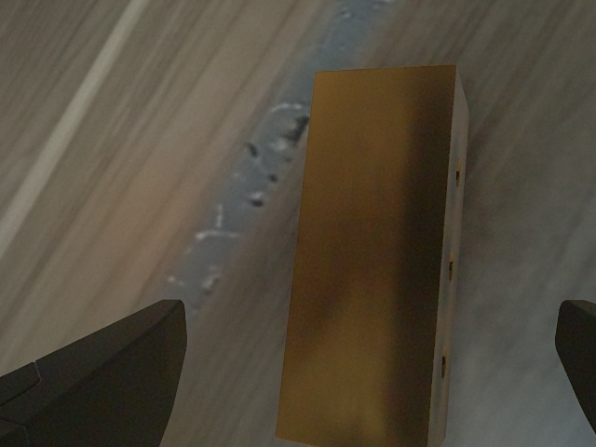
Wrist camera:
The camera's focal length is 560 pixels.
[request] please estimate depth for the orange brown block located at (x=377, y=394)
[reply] around 14.1cm
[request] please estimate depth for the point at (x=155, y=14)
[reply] around 24.1cm
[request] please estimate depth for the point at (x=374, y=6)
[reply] around 20.1cm
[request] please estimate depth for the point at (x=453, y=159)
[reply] around 15.2cm
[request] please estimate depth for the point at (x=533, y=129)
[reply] around 17.4cm
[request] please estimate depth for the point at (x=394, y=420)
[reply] around 13.8cm
